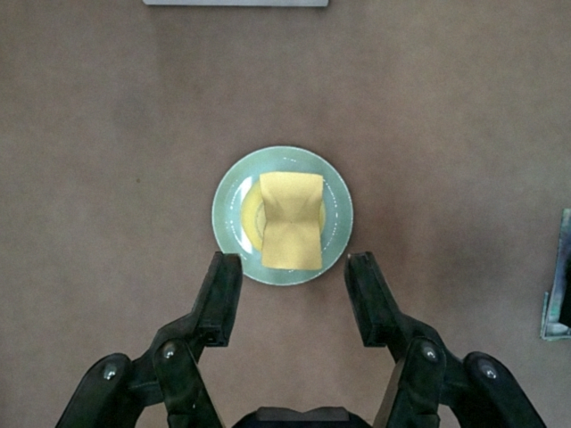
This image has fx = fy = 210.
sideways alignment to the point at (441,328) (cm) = right 23.4
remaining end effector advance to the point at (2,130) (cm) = 19.0
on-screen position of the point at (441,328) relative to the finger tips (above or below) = below
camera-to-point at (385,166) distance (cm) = 28.6
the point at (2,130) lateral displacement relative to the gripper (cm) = left 38.8
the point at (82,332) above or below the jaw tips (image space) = below
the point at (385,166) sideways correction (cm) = right 13.2
